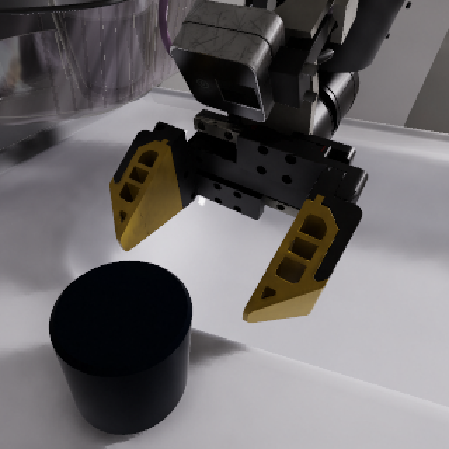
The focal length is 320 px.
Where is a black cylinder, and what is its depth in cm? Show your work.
Pixel: (101, 313)
Endpoints: (120, 260), (120, 434)
Size in the image = 434 − 260 = 174 px
Actual size ≈ 6.7 cm
Depth = focal length × actual size / size in the image = 320 × 6.7 / 174 = 12.3 cm
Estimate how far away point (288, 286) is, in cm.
14.2
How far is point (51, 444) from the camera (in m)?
0.125
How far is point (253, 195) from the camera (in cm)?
20.8
